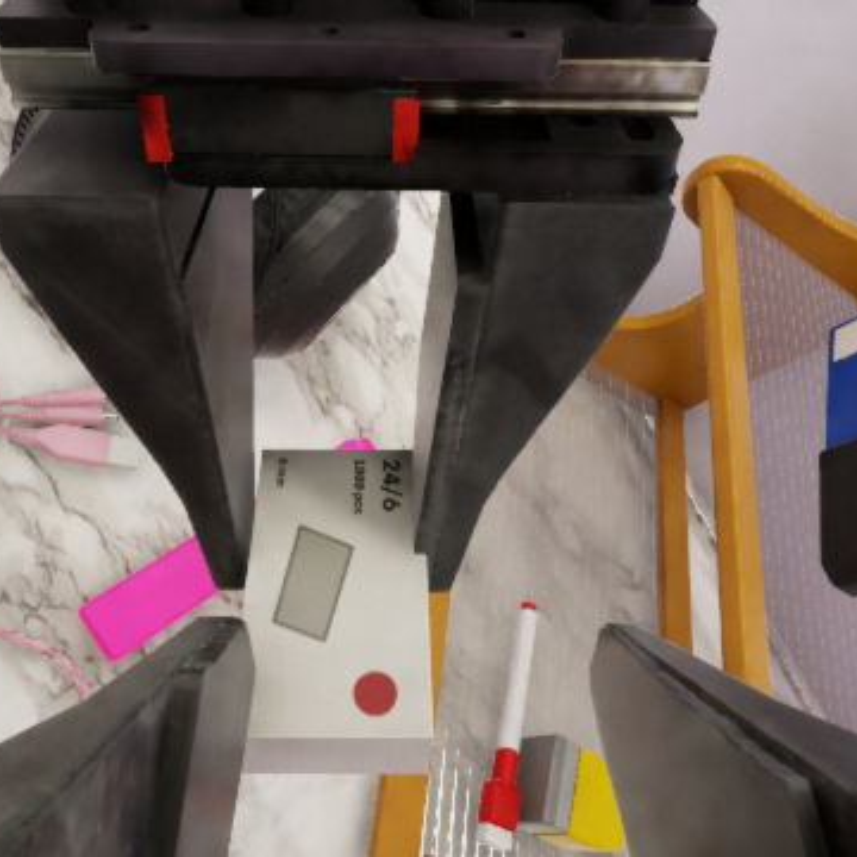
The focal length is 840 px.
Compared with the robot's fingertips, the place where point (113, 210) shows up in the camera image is higher.
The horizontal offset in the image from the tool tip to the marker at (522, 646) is 6 cm right.
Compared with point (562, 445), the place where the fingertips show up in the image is lower.
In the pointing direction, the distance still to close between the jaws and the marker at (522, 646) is 16 cm.
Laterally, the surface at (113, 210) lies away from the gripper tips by 4 cm left.
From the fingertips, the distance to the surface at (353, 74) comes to 7 cm.
